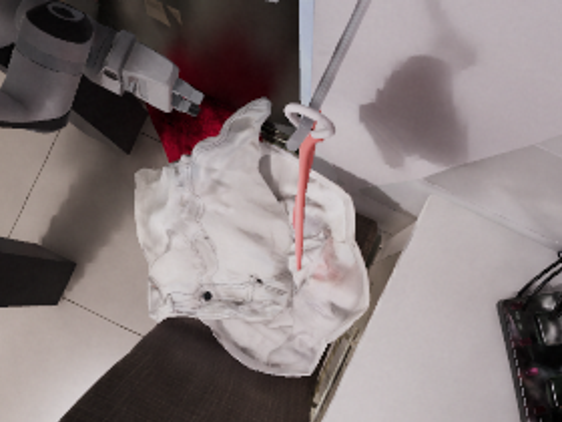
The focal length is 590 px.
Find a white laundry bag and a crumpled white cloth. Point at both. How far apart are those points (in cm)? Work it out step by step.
White laundry bag: pixel (354, 314), depth ≈ 106.5 cm
Crumpled white cloth: pixel (237, 238), depth ≈ 106.4 cm
Gap in the image plane ≈ 24.9 cm
Depth gap = 106.5 − 106.4 = 0.1 cm
Total distance = √(gap in the image plane² + depth gap²) = √(24.9² + 0.1²) = 24.9 cm
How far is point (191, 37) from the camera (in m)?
1.304
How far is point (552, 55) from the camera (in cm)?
42.8
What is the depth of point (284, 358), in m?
1.120
